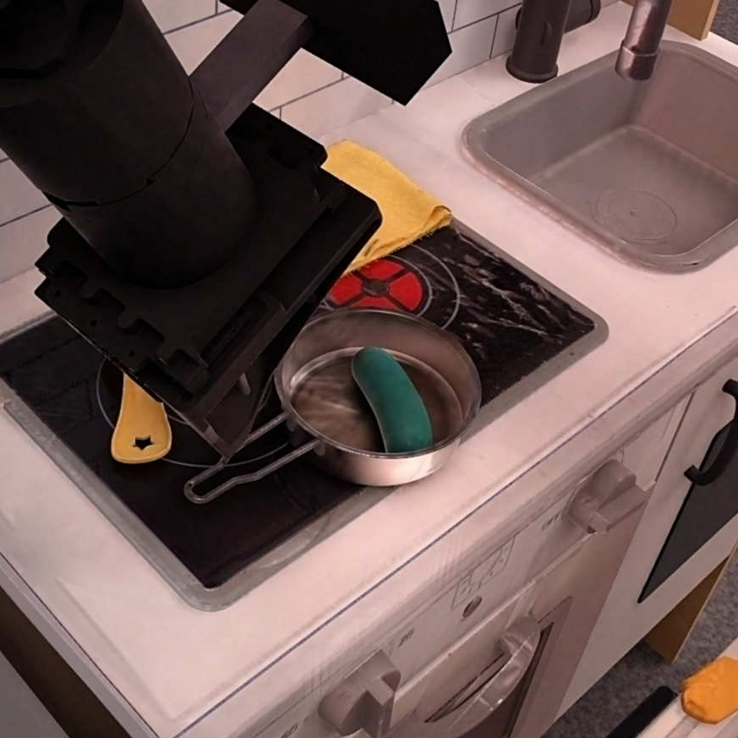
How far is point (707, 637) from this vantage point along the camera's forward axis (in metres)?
1.261

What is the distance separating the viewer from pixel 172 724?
44.6 centimetres

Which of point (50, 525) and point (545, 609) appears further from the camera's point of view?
point (545, 609)

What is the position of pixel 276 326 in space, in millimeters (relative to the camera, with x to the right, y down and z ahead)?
(-32, -14, 394)

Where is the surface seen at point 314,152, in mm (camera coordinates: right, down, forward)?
(-19, -74, 397)

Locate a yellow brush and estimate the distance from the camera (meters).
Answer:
(137, 424), 0.543 meters

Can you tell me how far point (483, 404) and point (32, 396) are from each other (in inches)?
8.62

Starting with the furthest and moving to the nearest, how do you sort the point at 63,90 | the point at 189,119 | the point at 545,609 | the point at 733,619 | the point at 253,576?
the point at 733,619
the point at 545,609
the point at 253,576
the point at 189,119
the point at 63,90

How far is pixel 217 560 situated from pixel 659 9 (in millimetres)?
392

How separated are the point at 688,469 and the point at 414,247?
9.89 inches

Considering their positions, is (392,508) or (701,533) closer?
(392,508)

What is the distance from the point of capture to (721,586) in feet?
4.301

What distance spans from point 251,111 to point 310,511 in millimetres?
190

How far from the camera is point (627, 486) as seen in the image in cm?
62.7

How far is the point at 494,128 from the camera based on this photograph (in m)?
0.758

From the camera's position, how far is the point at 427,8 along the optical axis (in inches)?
14.25

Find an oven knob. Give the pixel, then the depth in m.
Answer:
(600,510), 0.613 m

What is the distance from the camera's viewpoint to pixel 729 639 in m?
1.262

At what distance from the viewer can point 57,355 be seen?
0.571 m
